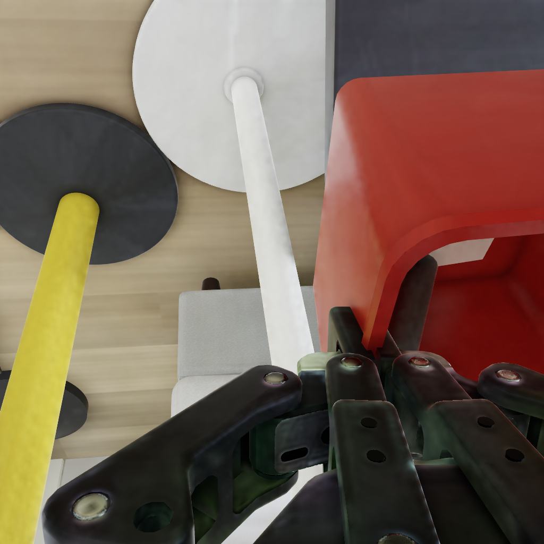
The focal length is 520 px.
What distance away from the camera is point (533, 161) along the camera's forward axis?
5.17 inches

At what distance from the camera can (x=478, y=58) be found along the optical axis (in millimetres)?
373

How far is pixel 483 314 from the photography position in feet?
0.828

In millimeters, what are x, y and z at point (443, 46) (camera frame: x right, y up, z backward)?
(121, 158, -364)

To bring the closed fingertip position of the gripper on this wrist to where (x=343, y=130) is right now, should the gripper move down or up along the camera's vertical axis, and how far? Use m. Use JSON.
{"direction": "up", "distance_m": 0.065}

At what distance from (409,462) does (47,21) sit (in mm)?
793

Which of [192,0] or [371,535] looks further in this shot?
[192,0]

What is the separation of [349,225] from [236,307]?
816mm

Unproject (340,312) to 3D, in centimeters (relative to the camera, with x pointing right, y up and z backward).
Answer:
(2.1, -1.2, -15.7)

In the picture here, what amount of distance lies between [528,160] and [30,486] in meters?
0.567

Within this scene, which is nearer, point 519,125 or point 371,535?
point 371,535

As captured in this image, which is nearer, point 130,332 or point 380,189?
point 380,189

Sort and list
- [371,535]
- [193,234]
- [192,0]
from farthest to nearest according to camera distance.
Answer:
[193,234]
[192,0]
[371,535]

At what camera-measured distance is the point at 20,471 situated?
0.535 meters

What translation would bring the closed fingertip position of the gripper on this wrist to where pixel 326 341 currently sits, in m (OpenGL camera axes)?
(-0.003, -0.008, -0.044)

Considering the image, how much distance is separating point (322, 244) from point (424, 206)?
10.2cm

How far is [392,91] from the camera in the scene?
169 millimetres

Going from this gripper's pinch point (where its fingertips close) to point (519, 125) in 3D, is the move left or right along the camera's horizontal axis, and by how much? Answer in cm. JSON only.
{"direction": "right", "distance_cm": 4.6}

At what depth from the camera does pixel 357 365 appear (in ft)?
0.388

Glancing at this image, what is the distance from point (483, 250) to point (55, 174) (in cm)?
73.3

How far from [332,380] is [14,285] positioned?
3.487ft

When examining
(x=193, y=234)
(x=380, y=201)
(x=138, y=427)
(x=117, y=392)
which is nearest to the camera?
(x=380, y=201)

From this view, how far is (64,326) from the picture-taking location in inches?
26.40

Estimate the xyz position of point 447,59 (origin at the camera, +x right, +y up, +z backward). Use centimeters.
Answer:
(12.5, 15.2, -37.1)

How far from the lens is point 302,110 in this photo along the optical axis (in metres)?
0.817

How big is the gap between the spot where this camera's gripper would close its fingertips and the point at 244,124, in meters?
0.562

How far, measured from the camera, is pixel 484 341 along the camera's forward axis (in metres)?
0.243
